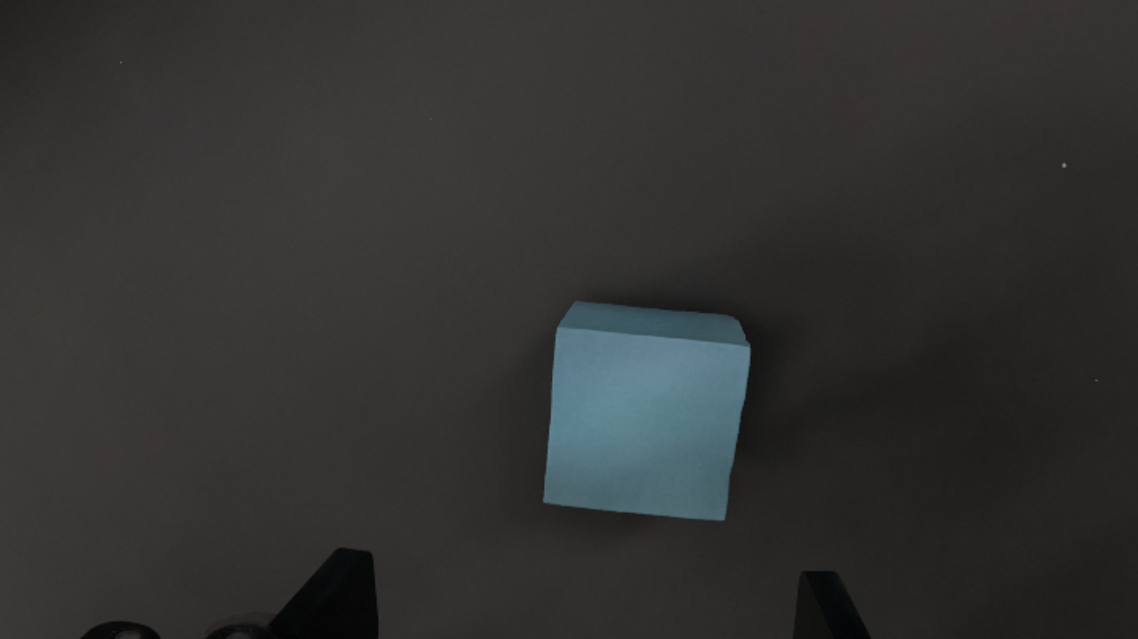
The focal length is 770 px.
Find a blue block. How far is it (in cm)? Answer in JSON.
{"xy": [627, 434], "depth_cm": 23.9}
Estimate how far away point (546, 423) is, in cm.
30.1
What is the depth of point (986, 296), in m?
0.282
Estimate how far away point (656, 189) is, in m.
0.282
